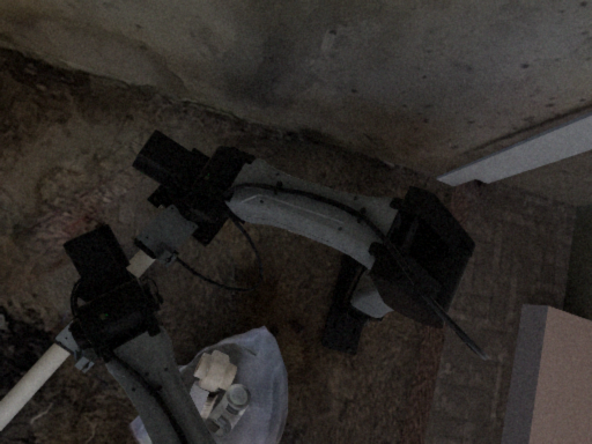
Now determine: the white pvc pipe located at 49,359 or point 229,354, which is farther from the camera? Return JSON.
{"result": "point 229,354"}

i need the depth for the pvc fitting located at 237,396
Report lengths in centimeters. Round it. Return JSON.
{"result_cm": 68}

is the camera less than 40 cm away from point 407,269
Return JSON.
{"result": true}

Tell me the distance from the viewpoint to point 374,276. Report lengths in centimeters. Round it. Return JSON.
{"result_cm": 35}

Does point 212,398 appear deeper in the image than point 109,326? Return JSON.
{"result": true}

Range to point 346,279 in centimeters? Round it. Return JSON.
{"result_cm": 78}

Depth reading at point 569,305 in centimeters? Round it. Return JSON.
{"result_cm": 83}

